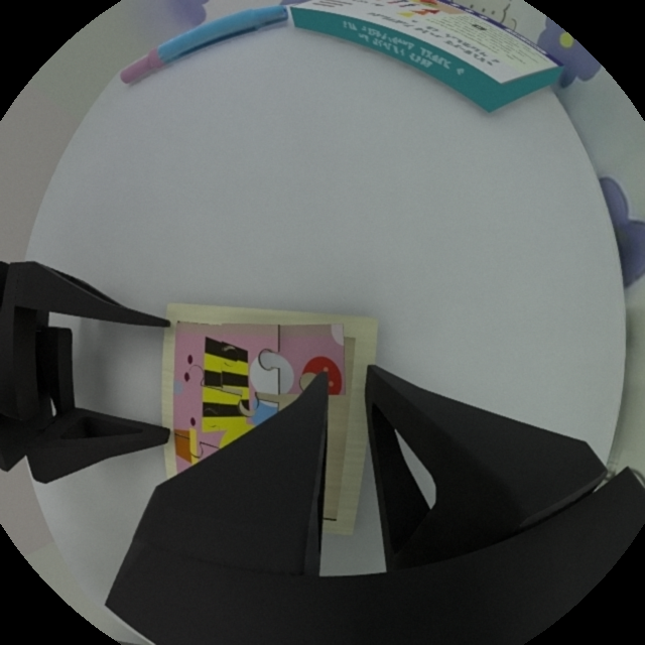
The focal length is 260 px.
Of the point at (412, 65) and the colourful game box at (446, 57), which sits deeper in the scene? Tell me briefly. The point at (412, 65) is the more distant one.
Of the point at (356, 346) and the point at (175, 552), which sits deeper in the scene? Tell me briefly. The point at (356, 346) is the more distant one.
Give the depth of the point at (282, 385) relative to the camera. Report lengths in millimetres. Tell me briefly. Its depth is about 110 millimeters.
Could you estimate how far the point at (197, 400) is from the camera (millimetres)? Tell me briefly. 115 millimeters or so.
